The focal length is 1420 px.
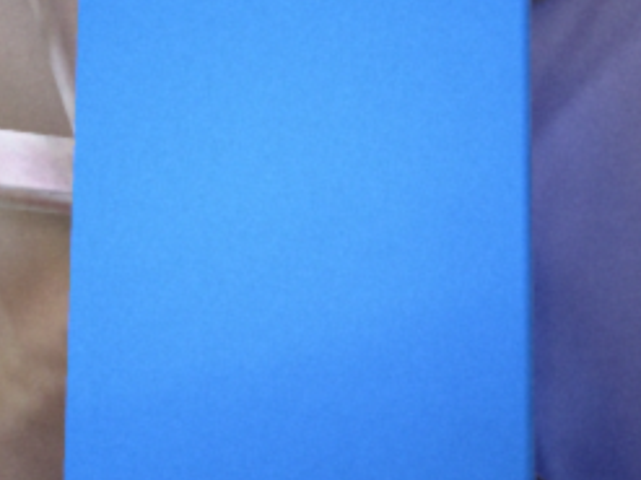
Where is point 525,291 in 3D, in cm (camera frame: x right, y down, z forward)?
(1.2, 0.3, 8.3)

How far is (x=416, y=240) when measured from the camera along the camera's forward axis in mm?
83

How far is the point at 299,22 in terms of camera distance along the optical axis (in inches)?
3.37

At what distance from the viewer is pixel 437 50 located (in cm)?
8.5

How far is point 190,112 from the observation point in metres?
0.09

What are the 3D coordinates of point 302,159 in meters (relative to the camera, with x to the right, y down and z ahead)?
(-0.001, -0.005, 0.084)

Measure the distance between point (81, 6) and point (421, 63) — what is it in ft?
0.07

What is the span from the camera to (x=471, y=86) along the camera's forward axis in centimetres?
8.4

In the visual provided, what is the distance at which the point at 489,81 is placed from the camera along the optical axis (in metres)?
0.08

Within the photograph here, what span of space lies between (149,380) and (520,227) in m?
0.02

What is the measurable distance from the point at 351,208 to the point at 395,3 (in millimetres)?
13

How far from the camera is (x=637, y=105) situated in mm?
324

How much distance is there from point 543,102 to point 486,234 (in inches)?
10.85

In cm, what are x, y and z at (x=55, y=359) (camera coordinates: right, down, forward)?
(-10.0, 4.5, 53.1)

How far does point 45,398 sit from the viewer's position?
1.686 feet

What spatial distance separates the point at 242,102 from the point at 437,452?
0.02 metres

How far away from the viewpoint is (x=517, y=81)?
84 millimetres

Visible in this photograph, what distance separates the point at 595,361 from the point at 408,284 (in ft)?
0.83
